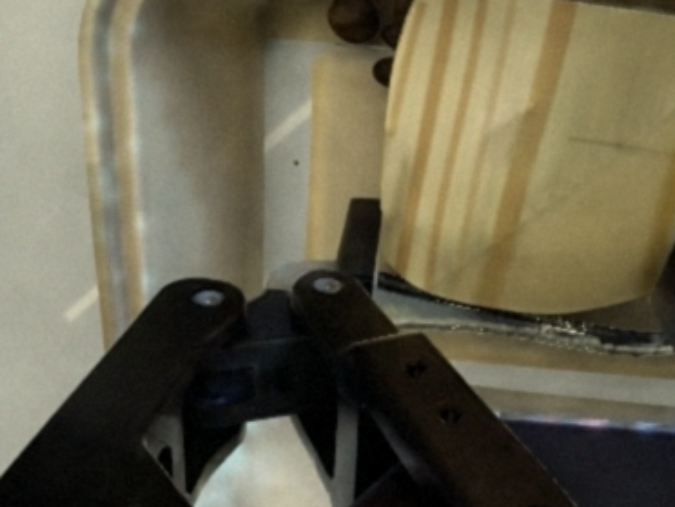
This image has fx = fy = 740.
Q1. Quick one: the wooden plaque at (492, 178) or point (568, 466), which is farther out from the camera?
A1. the wooden plaque at (492, 178)

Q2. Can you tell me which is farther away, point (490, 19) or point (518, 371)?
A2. point (518, 371)

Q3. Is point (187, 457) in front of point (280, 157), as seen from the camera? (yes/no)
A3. yes

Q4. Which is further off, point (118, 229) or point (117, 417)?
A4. point (118, 229)

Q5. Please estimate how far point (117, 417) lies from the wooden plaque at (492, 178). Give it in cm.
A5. 8.8 centimeters

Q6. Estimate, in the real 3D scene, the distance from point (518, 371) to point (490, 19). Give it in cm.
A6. 11.0 centimeters

